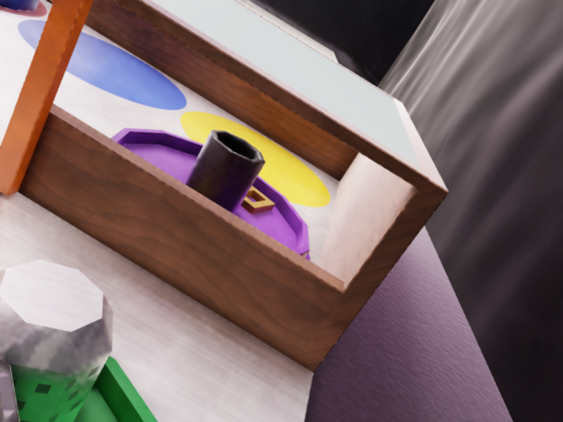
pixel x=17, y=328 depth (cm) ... 6.2
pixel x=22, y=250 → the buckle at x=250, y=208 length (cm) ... 8.6
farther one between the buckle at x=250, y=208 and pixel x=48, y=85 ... buckle at x=250, y=208
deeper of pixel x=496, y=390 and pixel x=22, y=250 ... pixel x=496, y=390
